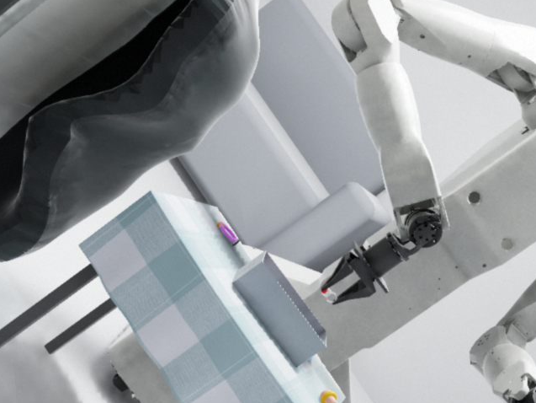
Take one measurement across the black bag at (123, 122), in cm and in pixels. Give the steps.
Physical size ≈ 16.8 cm
Edges: (85, 72), (156, 165)
Apparent size = √((156 − 85)² + (165 − 72)²) = 117 px
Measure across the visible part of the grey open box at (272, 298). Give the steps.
Physical size ≈ 19.7 cm
Edges: (246, 263), (314, 354)
Apparent size = √((314 − 246)² + (354 − 263)²) = 114 px
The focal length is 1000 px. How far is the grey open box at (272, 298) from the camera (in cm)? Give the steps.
Distance = focal length × physical size ÷ apparent size = 1000 × 19.7 ÷ 114 = 172.8 cm
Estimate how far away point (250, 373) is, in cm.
157.4
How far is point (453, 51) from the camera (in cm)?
203.2
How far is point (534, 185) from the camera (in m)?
2.069
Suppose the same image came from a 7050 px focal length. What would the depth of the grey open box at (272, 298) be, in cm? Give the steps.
Distance = focal length × physical size ÷ apparent size = 7050 × 19.7 ÷ 114 = 1218.3 cm
